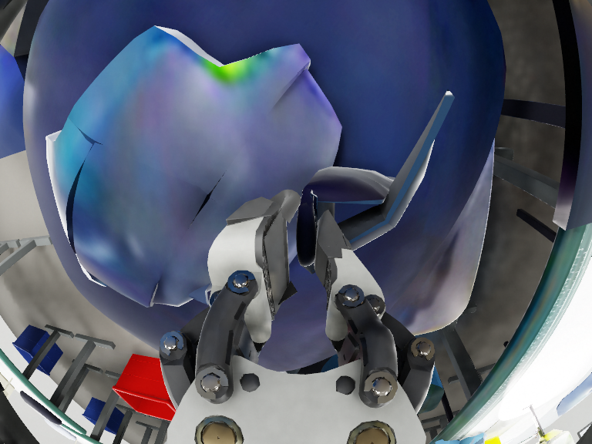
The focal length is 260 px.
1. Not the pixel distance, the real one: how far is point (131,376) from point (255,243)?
1833 millimetres
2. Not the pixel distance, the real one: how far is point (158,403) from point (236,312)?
2006 millimetres
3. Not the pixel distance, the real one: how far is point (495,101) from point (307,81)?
202 millimetres
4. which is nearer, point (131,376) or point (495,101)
point (495,101)
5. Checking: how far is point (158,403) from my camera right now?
1340 millimetres
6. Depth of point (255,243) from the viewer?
86 millimetres
